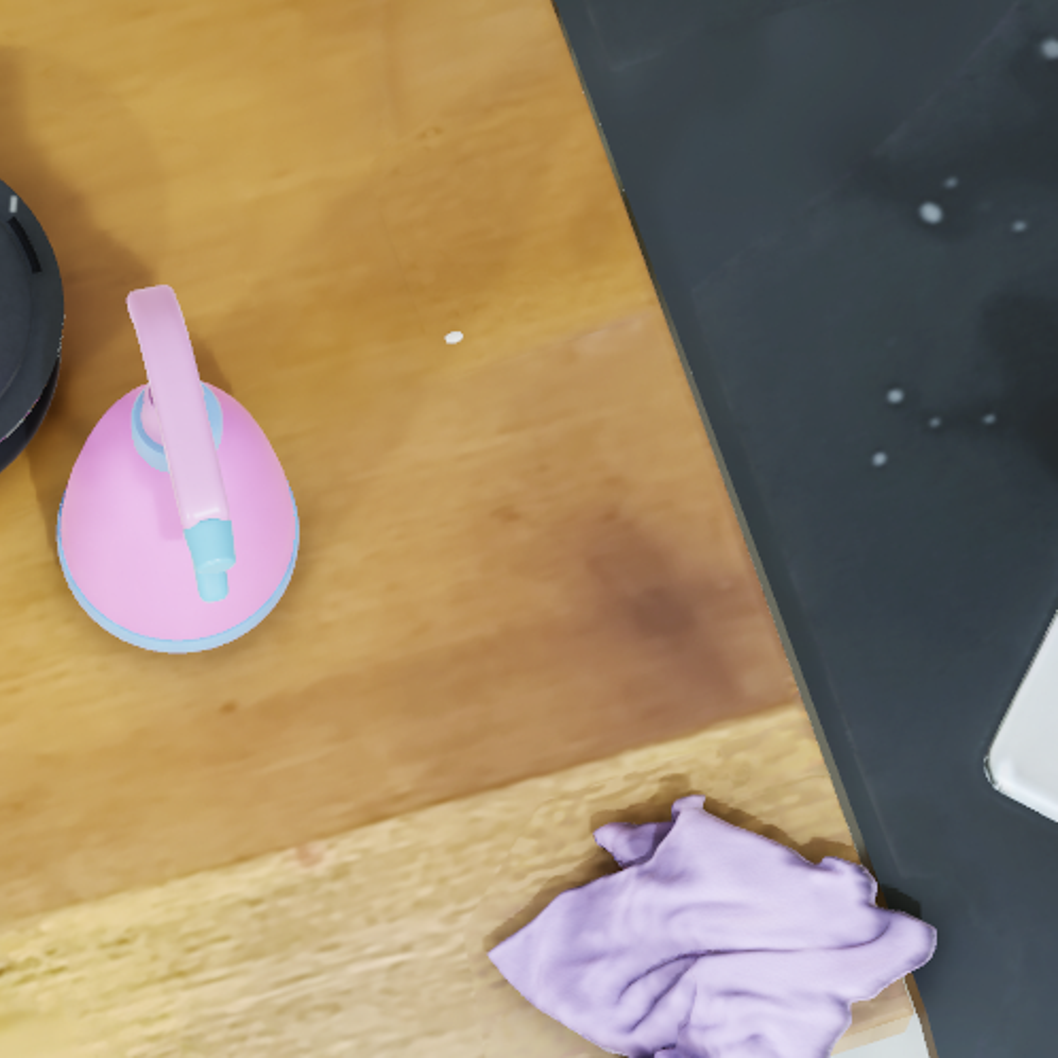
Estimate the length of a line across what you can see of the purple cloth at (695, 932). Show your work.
Physical span ≈ 10.2 cm
Edge pixels: (622, 868), (831, 1051)
Span in pixels = √((831 − 622)² + (1051 − 868)²) = 278 px
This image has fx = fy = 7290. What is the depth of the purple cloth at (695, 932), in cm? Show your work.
Depth = focal length × physical span ÷ span in pixels = 7290 × 10.2 ÷ 278 = 267.5 cm
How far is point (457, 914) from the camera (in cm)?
270.0
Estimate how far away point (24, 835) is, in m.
2.714
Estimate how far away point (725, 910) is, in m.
2.661
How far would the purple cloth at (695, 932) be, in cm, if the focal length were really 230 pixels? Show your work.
Depth = focal length × physical span ÷ span in pixels = 230 × 10.2 ÷ 278 = 8.4 cm
